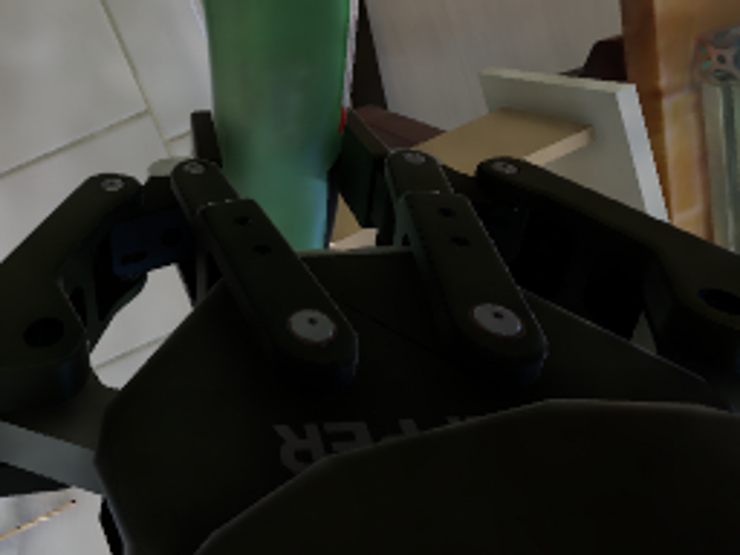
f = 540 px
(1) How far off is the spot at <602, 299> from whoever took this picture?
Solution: approx. 136 millimeters
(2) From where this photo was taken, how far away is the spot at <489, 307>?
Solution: approx. 89 millimeters
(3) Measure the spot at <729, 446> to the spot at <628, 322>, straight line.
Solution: approx. 85 millimeters
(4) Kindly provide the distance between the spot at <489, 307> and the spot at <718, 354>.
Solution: approx. 36 millimeters
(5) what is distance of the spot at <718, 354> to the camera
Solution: approx. 106 millimeters
